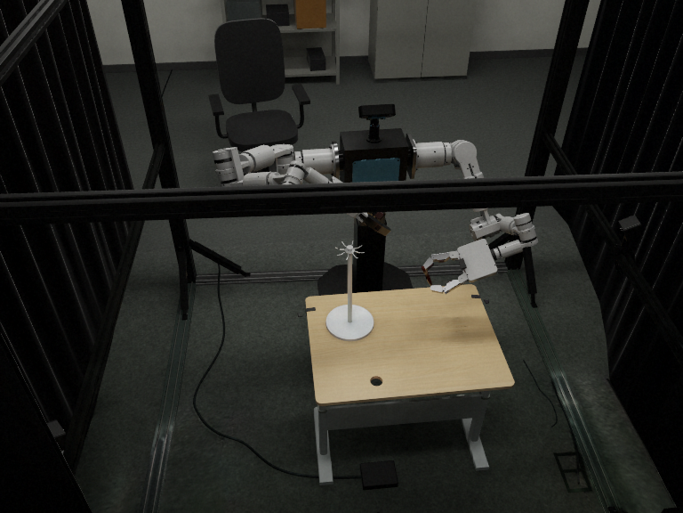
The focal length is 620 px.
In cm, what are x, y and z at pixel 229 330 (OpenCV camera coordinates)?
(-63.7, 42.0, 352.9)

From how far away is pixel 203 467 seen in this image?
9.453ft

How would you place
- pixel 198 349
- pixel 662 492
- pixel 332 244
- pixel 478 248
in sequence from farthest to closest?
1. pixel 332 244
2. pixel 198 349
3. pixel 662 492
4. pixel 478 248

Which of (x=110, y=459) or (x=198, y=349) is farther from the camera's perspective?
(x=198, y=349)

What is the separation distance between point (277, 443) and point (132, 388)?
2.739ft

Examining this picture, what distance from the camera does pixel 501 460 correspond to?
114.80 inches

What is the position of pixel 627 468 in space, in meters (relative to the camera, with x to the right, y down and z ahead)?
(1.326, 0.980, 2.892)

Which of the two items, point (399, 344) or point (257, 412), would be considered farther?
point (257, 412)

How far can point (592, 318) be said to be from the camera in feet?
11.88

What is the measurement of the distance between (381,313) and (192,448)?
1116mm

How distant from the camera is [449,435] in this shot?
3.02 meters

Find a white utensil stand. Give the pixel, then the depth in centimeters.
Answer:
(341,328), 269.1 centimeters

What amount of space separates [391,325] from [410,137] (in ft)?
2.78

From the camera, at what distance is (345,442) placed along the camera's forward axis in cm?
298.6

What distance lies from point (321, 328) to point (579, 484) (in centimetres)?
137.7

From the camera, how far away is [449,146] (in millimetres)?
2826

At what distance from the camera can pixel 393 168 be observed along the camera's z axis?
2.78 meters

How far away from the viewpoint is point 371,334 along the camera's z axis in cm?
268.0
